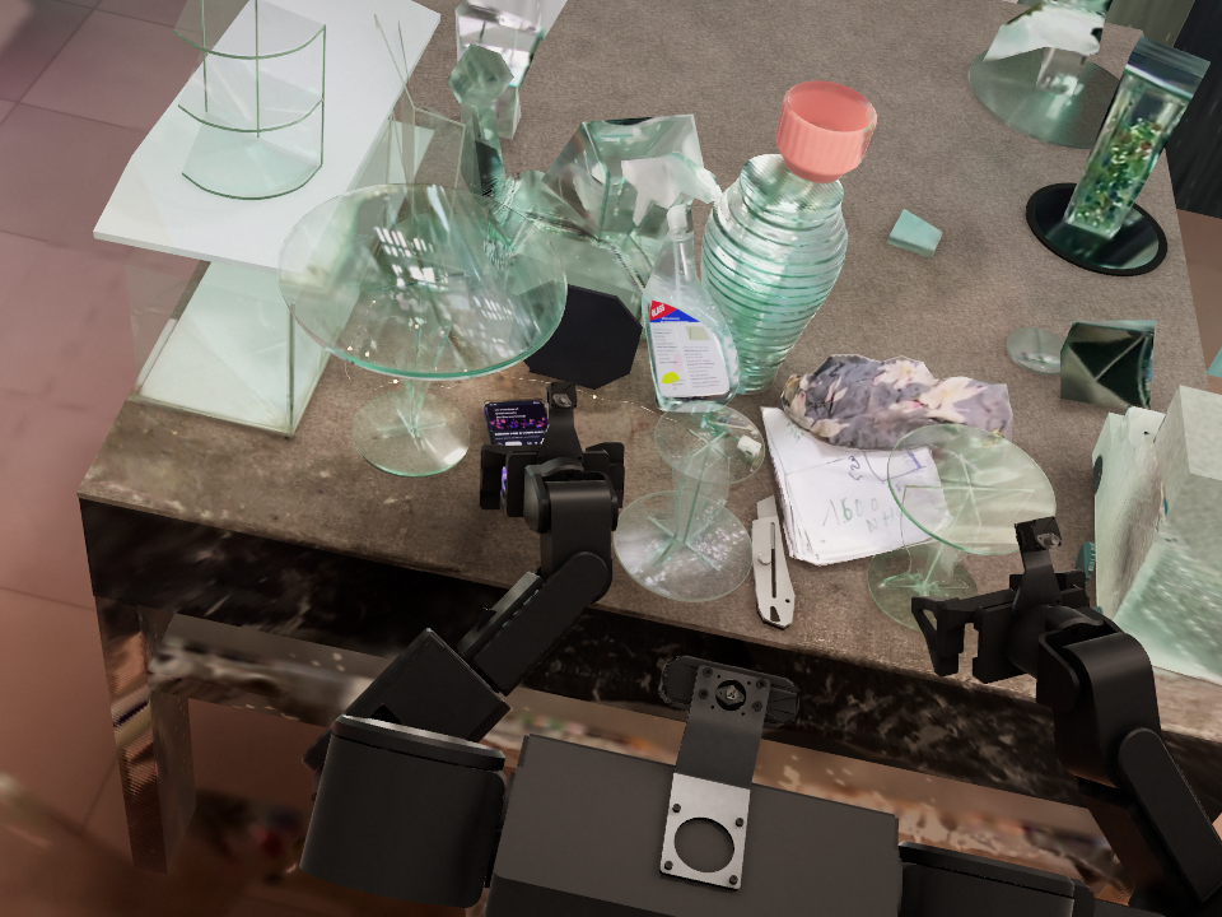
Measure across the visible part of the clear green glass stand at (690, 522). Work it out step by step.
Real size: about 20.5 cm
Edges: (666, 597), (729, 407)
Apparent size = sqrt((729 - 666)^2 + (597 - 407)^2) = 200 px
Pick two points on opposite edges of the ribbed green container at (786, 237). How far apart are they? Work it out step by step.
Real size: about 15.4 cm
Edges: (710, 212), (845, 257)
Apparent size = sqrt((845 - 710)^2 + (257 - 212)^2) = 142 px
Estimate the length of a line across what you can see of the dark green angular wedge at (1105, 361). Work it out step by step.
Real size: about 11.0 cm
Edges: (1060, 359), (1153, 365)
Apparent size = sqrt((1153 - 1060)^2 + (365 - 359)^2) = 93 px
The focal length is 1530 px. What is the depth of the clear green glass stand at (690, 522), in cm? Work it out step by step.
Distance = focal length * real size / apparent size = 1530 * 20.5 / 200 = 156.8 cm
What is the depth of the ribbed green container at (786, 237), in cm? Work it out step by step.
Distance = focal length * real size / apparent size = 1530 * 15.4 / 142 = 165.9 cm
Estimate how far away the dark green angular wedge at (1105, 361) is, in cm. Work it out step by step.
Distance = focal length * real size / apparent size = 1530 * 11.0 / 93 = 181.0 cm
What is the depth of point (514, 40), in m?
1.955
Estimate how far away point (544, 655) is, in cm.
140.4
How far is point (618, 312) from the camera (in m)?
1.681
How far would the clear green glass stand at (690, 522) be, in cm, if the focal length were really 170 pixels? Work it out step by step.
Distance = focal length * real size / apparent size = 170 * 20.5 / 200 = 17.4 cm
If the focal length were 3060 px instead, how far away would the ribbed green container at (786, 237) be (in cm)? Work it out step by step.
Distance = focal length * real size / apparent size = 3060 * 15.4 / 142 = 331.9 cm
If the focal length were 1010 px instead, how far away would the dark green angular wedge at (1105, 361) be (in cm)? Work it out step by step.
Distance = focal length * real size / apparent size = 1010 * 11.0 / 93 = 119.5 cm
